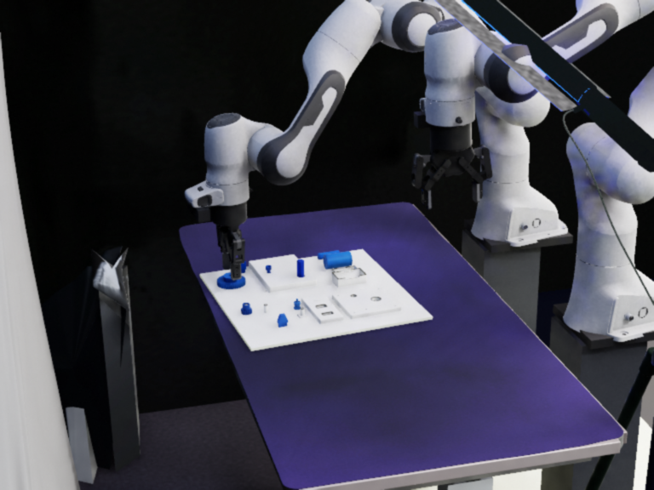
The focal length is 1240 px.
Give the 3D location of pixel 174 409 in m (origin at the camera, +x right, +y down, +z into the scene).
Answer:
(-0.474, 0.513, 3.856)

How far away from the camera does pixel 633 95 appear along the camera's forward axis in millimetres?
2297

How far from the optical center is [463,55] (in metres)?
2.136

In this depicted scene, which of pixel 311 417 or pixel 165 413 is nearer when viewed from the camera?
pixel 311 417

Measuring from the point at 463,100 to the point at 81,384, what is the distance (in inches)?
69.39

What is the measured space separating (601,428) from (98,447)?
1.835 metres

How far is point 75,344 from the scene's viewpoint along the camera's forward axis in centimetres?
352.0

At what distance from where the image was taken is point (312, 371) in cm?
230.1

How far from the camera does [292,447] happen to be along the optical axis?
6.740ft

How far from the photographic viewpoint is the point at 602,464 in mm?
2213

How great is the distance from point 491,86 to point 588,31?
0.634ft

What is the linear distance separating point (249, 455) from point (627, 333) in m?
1.522

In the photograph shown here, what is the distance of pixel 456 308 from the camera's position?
8.355ft

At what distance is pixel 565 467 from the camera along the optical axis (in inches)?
99.59

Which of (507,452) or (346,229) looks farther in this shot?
(346,229)

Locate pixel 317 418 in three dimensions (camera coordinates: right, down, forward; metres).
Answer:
(-0.017, 0.300, 2.143)
